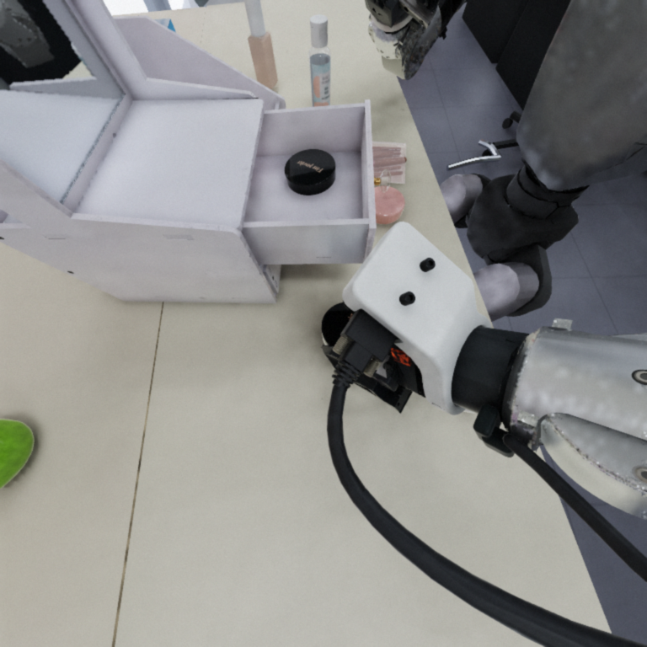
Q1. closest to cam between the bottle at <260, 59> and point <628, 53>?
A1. Point <628, 53>.

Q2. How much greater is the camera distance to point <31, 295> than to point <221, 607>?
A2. 101mm.

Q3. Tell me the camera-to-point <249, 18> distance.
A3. 327mm.

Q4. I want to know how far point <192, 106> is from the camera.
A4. 205mm.

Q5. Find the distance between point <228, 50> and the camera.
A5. 461mm.

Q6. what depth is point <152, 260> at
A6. 187mm.

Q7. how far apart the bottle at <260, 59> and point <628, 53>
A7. 454mm.

